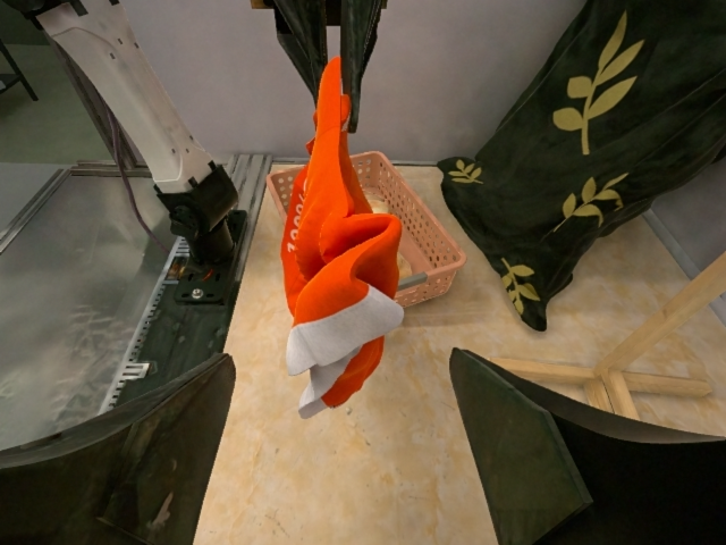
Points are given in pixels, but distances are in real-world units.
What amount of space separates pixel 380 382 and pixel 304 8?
15.51 inches

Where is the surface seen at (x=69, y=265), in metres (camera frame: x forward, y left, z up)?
(0.624, 0.499, 0.013)

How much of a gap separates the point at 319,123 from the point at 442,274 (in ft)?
1.224

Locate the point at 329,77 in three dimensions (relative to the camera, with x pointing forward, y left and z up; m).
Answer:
(0.132, 0.012, 0.070)

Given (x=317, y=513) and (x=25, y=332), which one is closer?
(x=317, y=513)

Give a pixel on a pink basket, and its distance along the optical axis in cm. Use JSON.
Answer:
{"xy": [411, 294], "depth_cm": 50.9}

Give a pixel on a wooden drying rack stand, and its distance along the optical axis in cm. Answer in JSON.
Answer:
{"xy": [622, 401], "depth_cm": 40.3}

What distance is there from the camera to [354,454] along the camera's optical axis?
40.5 centimetres

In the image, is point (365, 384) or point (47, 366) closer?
point (365, 384)

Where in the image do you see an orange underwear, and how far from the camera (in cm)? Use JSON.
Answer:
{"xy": [338, 323], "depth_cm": 12.1}

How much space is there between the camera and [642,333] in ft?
1.239

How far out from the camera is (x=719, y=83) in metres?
0.382

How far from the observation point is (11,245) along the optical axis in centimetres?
64.7

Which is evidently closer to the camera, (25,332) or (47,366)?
(47,366)

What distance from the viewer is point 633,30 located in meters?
0.466

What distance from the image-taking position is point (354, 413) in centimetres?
43.4

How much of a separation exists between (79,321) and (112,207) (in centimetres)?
27.2

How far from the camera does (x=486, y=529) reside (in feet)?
1.199

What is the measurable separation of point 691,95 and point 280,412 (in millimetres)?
582

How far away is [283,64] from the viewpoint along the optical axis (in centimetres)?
66.7
